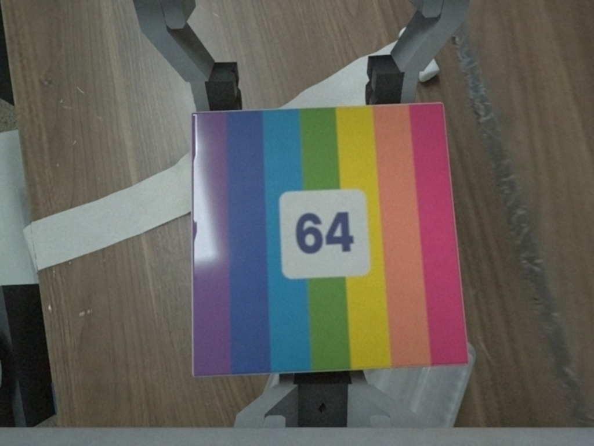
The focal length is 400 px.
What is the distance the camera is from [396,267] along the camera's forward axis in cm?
12.3

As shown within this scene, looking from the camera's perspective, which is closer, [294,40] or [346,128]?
[346,128]

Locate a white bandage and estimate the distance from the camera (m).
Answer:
[66, 233], 0.395 m

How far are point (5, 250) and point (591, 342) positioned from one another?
1059mm

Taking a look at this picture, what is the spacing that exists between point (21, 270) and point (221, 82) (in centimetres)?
96.1

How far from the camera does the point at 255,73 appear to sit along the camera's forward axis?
41.6cm

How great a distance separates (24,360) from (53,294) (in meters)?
0.074

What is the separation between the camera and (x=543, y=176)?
1.322ft

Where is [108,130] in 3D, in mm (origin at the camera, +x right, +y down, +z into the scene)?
(-192, -94, 409)

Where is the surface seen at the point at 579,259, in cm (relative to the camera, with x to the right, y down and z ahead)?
(27.8, 3.6, 39.3)

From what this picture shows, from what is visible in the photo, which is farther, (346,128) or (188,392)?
(188,392)

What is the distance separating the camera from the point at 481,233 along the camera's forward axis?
39.6 centimetres

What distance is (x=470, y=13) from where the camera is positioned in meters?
0.424

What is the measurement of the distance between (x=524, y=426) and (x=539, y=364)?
0.058 m

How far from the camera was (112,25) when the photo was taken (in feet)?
1.387

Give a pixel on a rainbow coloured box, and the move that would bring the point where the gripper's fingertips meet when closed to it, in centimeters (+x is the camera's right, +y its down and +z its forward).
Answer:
(323,262), offset (0.0, -4.5, -2.6)

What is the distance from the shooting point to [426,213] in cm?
12.5

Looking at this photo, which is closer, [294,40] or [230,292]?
[230,292]

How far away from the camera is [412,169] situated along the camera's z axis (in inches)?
5.01
